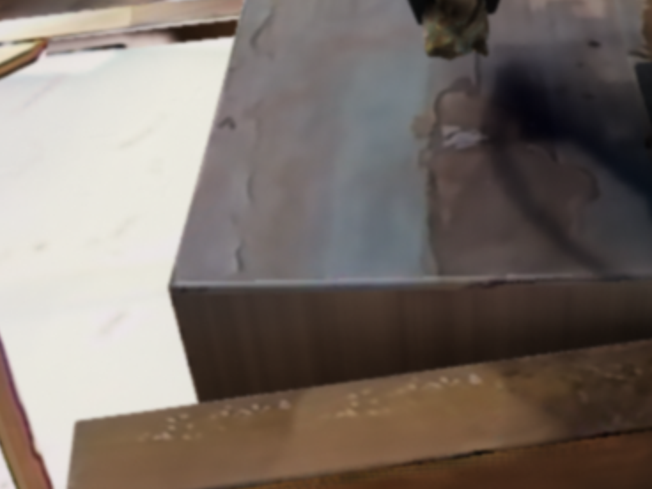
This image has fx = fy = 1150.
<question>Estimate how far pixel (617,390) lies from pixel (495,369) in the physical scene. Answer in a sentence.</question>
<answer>A string stretched from pixel (495,369) to pixel (617,390) would measure 3.2 cm.</answer>
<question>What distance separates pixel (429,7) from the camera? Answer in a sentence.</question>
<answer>From where the picture was taken, pixel (429,7) is about 35.1 cm away.</answer>
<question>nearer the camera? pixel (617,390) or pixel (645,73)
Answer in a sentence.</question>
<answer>Between pixel (617,390) and pixel (645,73), the lens is nearest to pixel (617,390).</answer>
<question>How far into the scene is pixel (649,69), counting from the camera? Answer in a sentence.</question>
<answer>The z-distance from the camera to pixel (649,69) is 38.1 cm.</answer>
